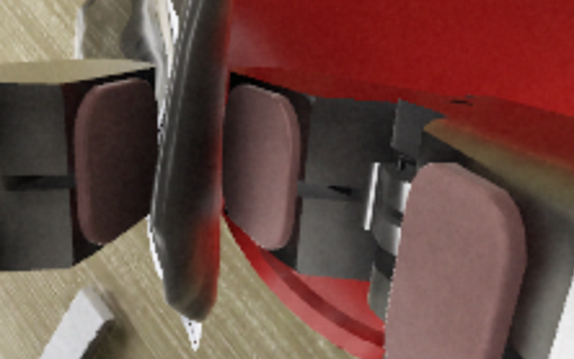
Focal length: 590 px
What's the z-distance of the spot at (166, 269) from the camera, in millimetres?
About 114 millimetres
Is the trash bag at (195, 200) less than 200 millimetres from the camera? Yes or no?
Yes
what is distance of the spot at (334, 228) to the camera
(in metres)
About 0.107 metres
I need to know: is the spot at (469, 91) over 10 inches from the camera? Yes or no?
No
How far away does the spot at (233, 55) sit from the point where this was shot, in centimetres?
About 23.5 centimetres
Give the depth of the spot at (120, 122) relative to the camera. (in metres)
About 0.111 metres
